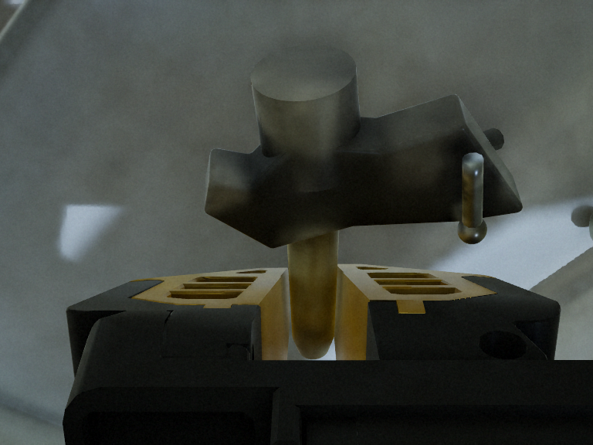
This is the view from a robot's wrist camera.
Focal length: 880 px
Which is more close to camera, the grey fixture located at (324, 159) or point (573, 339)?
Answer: The grey fixture located at (324, 159).
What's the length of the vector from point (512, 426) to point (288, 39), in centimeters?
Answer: 11.4 centimeters.
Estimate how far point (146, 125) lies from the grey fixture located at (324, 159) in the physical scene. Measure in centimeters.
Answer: 7.5 centimeters.
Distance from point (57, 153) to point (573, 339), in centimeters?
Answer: 13.8 centimeters.
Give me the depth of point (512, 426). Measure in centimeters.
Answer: 8.8 centimeters.
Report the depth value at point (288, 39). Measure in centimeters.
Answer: 18.4 centimeters.
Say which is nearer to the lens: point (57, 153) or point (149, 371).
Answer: Point (149, 371).
